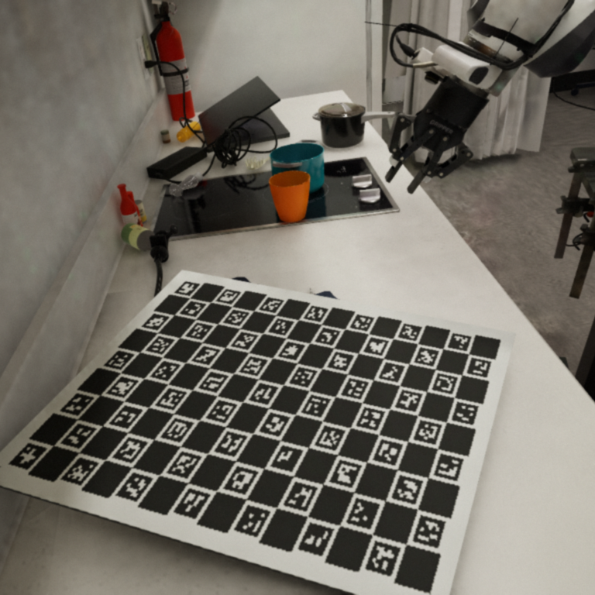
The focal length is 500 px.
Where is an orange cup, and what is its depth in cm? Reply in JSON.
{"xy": [283, 184], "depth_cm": 97.3}
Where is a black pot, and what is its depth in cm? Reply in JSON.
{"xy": [349, 136], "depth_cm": 123.5}
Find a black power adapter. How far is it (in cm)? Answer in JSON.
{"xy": [170, 166], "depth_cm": 125.7}
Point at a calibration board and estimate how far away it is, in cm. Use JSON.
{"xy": [225, 424], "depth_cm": 48.6}
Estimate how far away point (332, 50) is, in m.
1.742
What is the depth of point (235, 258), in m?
0.884
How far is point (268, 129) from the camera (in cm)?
144.0
